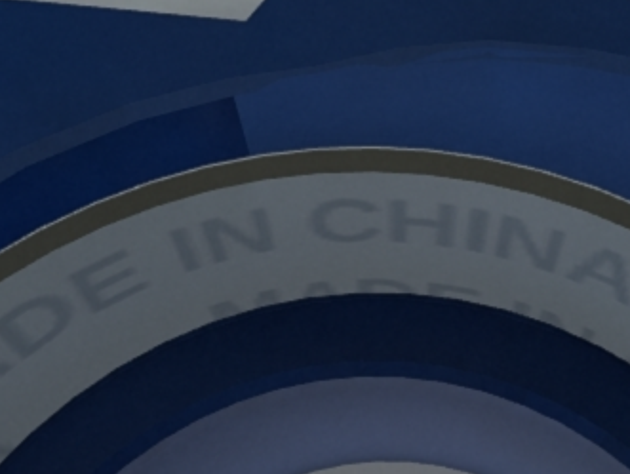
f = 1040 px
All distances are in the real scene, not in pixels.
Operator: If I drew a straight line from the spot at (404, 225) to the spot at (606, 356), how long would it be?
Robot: 19 mm
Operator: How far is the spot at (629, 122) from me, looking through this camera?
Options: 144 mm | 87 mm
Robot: 87 mm
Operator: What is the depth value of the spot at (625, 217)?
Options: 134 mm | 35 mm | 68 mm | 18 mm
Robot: 68 mm
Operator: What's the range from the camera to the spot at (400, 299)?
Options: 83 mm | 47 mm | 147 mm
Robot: 83 mm
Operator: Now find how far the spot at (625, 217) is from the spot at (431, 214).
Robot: 14 mm
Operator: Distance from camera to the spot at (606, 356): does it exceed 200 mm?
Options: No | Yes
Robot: No
